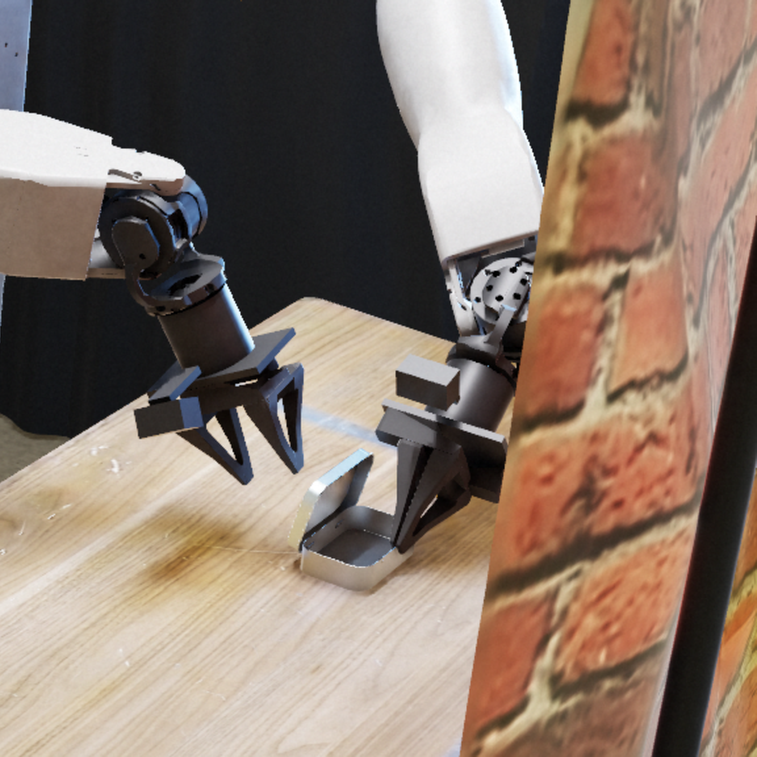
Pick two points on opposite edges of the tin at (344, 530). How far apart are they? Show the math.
True span: about 9.1 cm
Opposite edges: (321, 475), (369, 588)
Span in pixels = sqrt((369 - 321)^2 + (588 - 475)^2) = 123 px
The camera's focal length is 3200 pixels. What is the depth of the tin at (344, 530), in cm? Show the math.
Depth = focal length * true span / span in pixels = 3200 * 9.1 / 123 = 236.7 cm
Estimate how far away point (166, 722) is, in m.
2.188
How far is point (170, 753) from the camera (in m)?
2.151
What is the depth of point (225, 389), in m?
2.376
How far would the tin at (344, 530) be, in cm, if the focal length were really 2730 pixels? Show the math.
Depth = focal length * true span / span in pixels = 2730 * 9.1 / 123 = 202.0 cm
